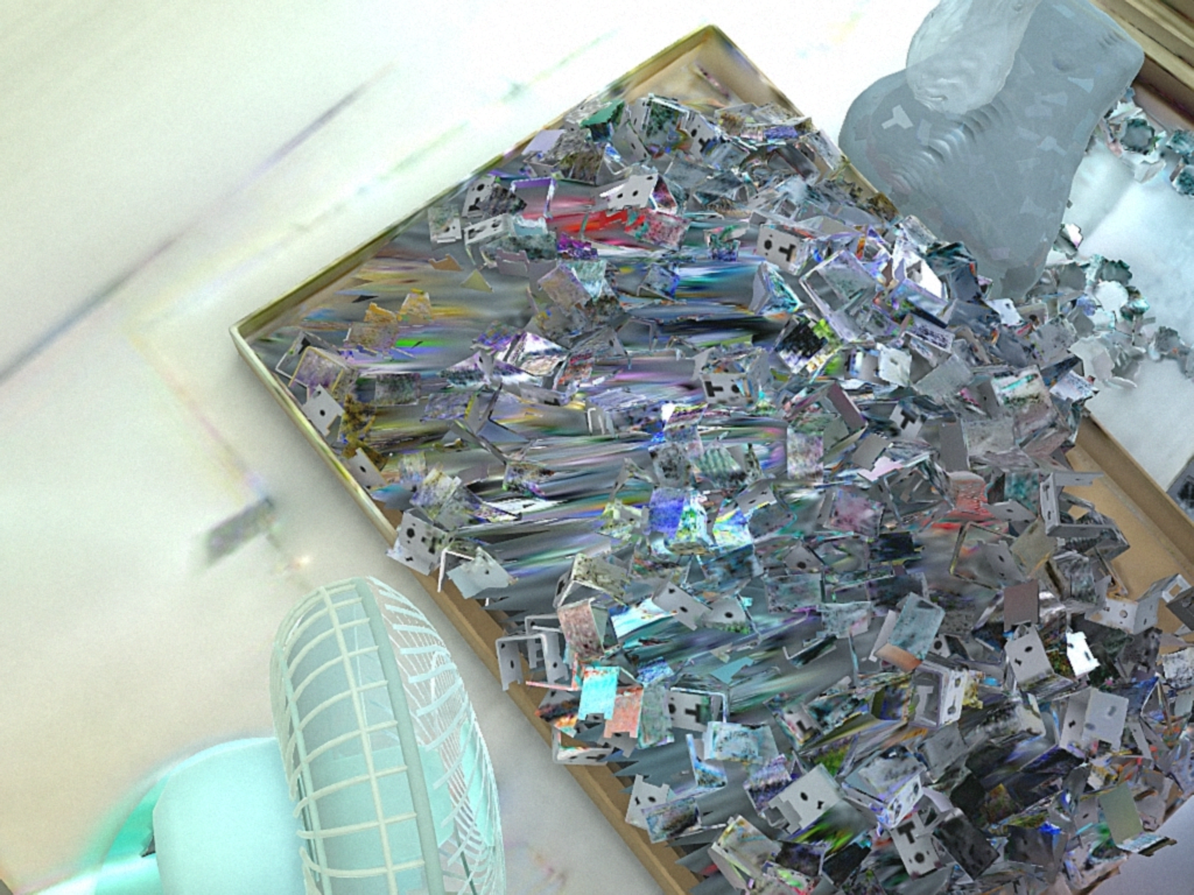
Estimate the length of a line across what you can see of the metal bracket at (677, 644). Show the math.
True size ≈ 17.3 cm
Edges: (553, 762), (762, 565)
Apparent size = √((762 − 553)² + (762 − 565)²) = 287 px
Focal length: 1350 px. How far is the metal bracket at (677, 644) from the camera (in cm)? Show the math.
Distance = focal length × true size / apparent size = 1350 × 17.3 / 287 = 81.4 cm
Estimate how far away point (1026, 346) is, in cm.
88.3
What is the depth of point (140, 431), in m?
0.922
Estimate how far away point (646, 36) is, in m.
1.061
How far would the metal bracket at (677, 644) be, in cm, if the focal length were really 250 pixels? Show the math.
Distance = focal length × true size / apparent size = 250 × 17.3 / 287 = 15.1 cm
